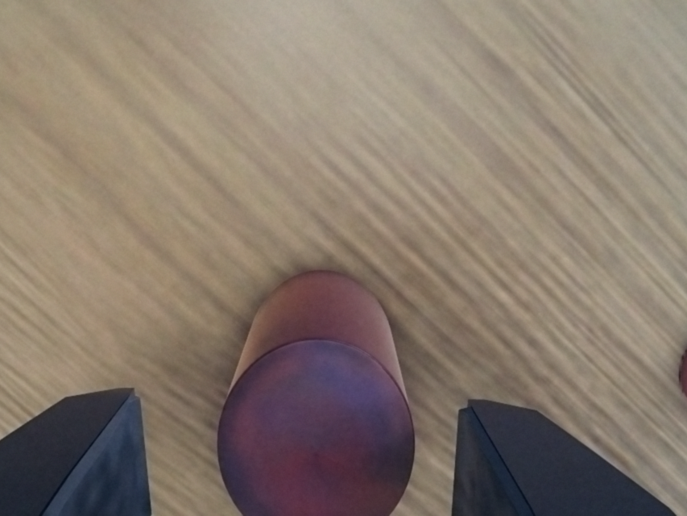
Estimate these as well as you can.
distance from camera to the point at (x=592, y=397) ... 144 mm
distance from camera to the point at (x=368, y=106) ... 125 mm
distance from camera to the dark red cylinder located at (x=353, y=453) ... 102 mm
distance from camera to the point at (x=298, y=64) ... 123 mm
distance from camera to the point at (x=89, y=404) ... 89 mm
